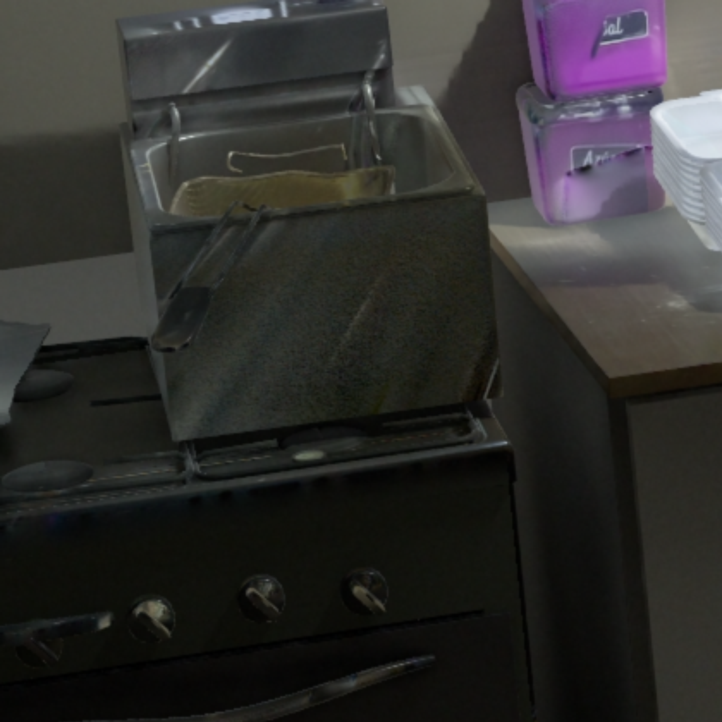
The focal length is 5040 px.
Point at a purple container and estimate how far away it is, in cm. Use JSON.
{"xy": [562, 193], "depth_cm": 445.7}
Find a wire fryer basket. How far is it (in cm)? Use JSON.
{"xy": [299, 191], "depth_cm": 426.0}
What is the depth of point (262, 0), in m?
4.381
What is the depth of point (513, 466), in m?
3.997
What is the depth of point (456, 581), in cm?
401.3
